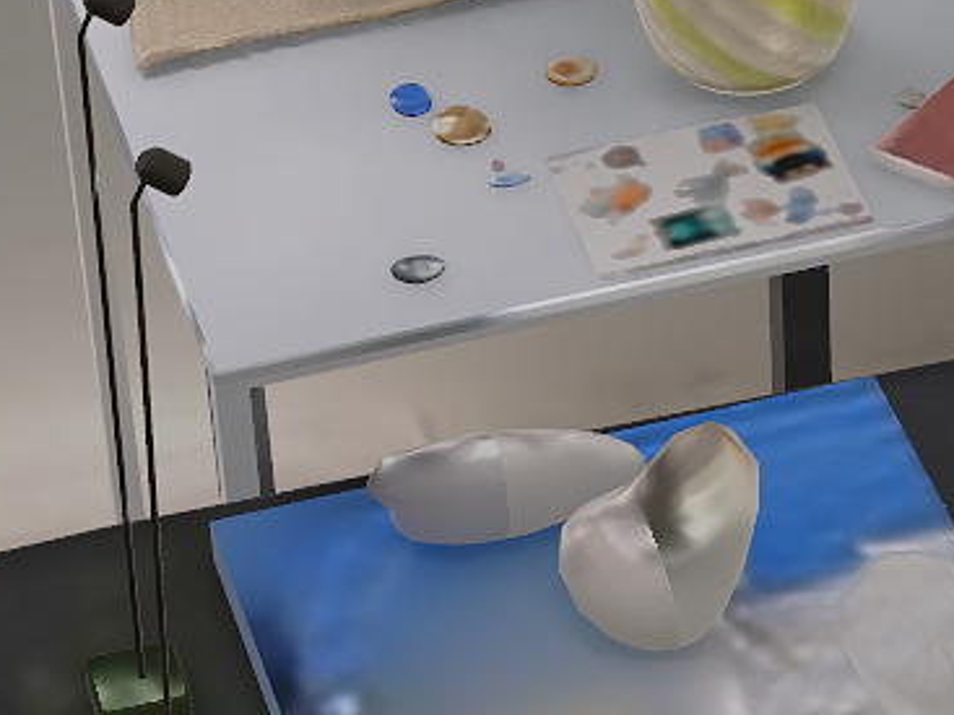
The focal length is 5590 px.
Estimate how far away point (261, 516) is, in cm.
388.7
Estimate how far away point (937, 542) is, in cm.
382.4
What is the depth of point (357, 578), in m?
3.83
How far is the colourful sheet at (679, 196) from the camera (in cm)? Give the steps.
Actual size ≈ 21.2 cm
Opposite edges: (572, 219), (844, 161)
Apparent size = sqrt((844 - 572)^2 + (219 - 161)^2) = 278 px
Distance = focal length * actual size / apparent size = 5590 * 21.2 / 278 = 426.3 cm
